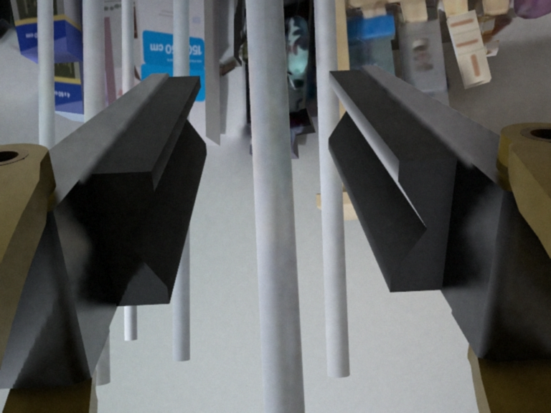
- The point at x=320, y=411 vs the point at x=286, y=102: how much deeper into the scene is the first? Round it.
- roughly 1.3 m
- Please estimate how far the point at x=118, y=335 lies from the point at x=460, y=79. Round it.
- roughly 1.2 m
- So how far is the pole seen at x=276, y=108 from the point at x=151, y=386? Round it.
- roughly 1.5 m
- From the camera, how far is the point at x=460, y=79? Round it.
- roughly 1.4 m
